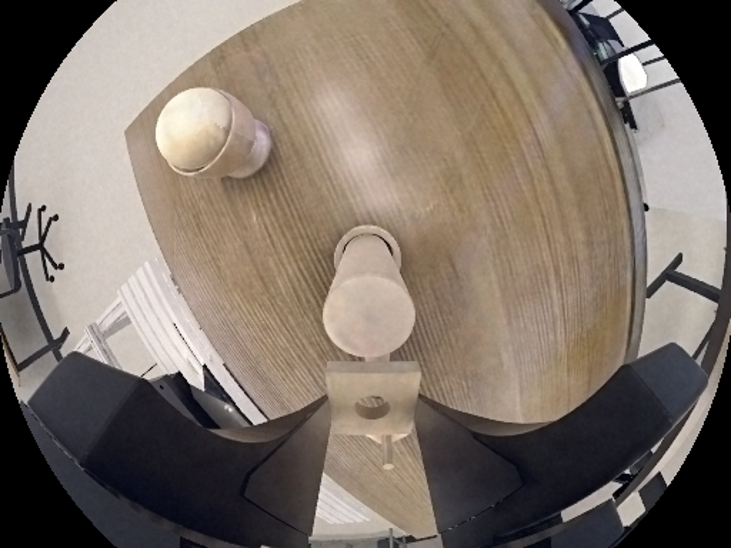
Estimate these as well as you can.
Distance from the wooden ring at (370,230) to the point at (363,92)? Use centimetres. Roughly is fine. 9 centimetres.
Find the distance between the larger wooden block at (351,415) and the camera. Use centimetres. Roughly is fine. 11 centimetres.
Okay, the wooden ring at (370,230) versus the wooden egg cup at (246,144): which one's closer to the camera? The wooden egg cup.
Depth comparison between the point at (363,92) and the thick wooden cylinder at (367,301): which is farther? The point at (363,92).
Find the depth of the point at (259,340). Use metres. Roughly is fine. 0.18 metres.
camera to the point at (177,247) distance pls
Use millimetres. 163 millimetres.
